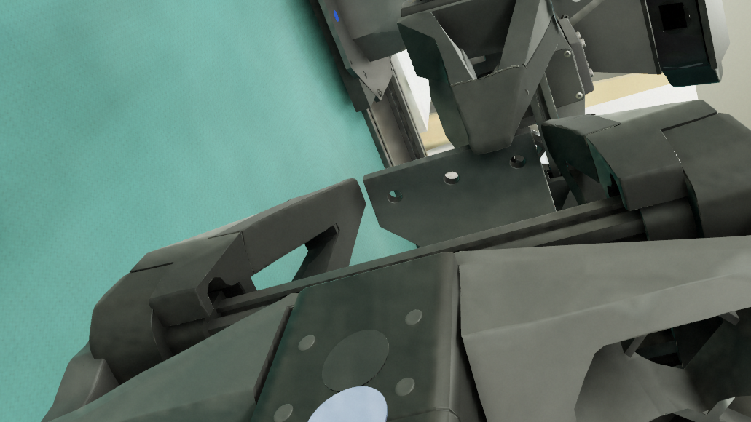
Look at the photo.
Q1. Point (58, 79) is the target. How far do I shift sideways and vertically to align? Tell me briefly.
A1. Shift it 172mm to the left and 2mm up.

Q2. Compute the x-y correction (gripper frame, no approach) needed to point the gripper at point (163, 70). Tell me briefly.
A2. The gripper should go 163mm to the left and 20mm down.

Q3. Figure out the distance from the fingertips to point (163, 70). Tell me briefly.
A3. 219mm in a straight line.

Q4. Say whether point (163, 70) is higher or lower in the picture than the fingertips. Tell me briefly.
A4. In the picture, point (163, 70) appears higher than the fingertips.

